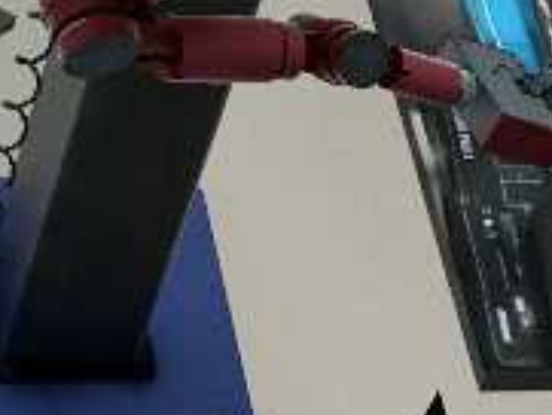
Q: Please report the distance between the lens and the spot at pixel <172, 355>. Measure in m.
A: 5.28
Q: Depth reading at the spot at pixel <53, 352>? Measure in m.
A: 5.20
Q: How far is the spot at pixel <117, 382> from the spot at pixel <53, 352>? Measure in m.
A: 0.09
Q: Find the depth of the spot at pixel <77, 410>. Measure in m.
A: 5.20
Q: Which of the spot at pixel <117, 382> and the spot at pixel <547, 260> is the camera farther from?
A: spot at pixel <117, 382>
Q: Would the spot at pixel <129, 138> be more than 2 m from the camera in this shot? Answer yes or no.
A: Yes
